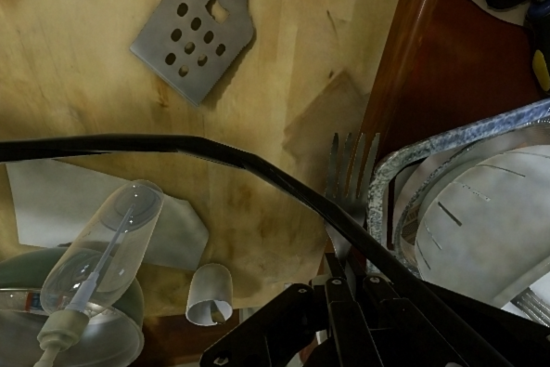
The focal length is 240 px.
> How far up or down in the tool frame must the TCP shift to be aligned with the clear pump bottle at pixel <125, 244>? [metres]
0.025 metres down
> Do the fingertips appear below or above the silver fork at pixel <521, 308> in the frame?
above
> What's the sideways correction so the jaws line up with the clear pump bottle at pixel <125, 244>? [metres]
0.217 metres left
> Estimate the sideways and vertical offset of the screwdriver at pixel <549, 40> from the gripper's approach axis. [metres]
0.195 metres right / 0.170 metres up
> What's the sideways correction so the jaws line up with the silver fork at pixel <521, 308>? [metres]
0.251 metres right
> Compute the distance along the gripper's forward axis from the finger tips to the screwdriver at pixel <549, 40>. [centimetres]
8.3 centimetres
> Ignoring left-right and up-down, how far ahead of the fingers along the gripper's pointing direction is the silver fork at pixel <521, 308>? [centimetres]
9.6 centimetres
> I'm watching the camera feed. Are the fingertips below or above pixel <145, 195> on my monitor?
below
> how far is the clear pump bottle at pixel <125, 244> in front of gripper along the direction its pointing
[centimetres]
10.7 centimetres
